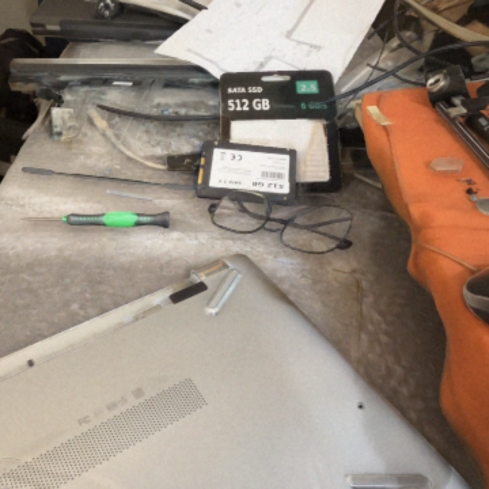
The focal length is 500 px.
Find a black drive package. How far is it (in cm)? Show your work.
Pixel: (254, 94)
Opposite edges: (217, 133), (337, 129)
Span in pixels = √((337 - 217)² + (133 - 129)²) = 120 px
Real span ≈ 13.0 cm
Distance from the camera = focal length × real span / span in pixels = 500 × 13.0 / 120 = 54.2 cm
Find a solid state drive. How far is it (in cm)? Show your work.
Pixel: (266, 179)
Opposite edges: (199, 168), (296, 178)
Span in pixels = √((296 - 199)² + (178 - 168)²) = 98 px
Real span ≈ 9.8 cm
Distance from the camera = focal length × real span / span in pixels = 500 × 9.8 / 98 = 50.0 cm
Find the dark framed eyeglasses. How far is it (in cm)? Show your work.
Pixel: (325, 235)
Opposite edges: (208, 209), (347, 233)
Span in pixels = √((347 - 208)² + (233 - 209)²) = 141 px
Real span ≈ 13.1 cm
Distance from the camera = focal length × real span / span in pixels = 500 × 13.1 / 141 = 46.5 cm
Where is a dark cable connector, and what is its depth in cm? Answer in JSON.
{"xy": [192, 159], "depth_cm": 53.3}
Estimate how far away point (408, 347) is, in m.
0.377
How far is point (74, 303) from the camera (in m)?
0.395
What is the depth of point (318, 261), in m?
0.440
